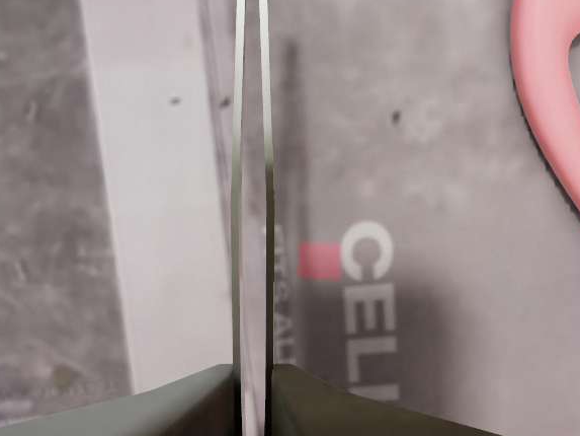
Seen from the camera, the spot at pixel column 332, row 102 lies at a depth of 17.1 cm.
The metal tweezers at column 237, row 352 is at a depth of 11.8 cm.
Measured from the camera, the spot at pixel column 95, row 174 is 17.3 cm away.
The straight-line distance between the metal tweezers at column 237, row 352 and the spot at pixel column 95, row 174 is 6.7 cm.
The spot at pixel column 332, row 102 lies at a distance from the spot at pixel column 112, row 105 of about 4.1 cm.
The distance separating the spot at pixel column 430, row 167 and the spot at pixel column 499, row 14 is roughly 3.1 cm.
